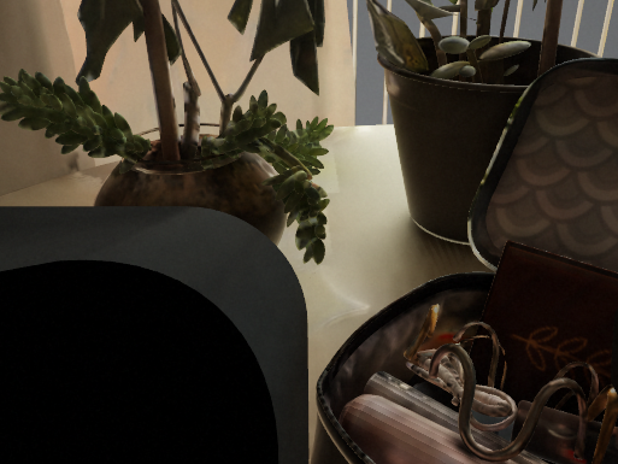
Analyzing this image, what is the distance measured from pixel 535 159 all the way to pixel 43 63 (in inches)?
15.02

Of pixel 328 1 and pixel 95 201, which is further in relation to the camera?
pixel 328 1

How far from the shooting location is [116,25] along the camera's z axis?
10.85 inches

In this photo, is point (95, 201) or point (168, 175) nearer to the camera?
point (168, 175)

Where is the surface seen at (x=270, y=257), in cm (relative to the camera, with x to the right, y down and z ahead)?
(-0.2, 0.1, 2.7)

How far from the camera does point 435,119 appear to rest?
1.107ft

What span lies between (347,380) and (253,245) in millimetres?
212

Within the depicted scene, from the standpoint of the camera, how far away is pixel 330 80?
1.927 feet

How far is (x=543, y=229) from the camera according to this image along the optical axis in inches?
10.74

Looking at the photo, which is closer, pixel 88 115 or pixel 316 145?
pixel 88 115

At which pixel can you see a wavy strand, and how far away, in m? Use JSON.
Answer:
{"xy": [595, 407], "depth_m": 0.195}

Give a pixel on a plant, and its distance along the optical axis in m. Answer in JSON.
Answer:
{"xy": [427, 95], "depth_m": 0.332}

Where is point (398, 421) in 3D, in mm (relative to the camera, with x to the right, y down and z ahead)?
(31, 66, 205)

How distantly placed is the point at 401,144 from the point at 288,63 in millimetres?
240

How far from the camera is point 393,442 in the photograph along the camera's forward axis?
0.201m

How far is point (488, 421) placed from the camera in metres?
0.232

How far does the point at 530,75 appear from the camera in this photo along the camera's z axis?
0.416 metres

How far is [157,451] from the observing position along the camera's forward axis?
1.25 inches
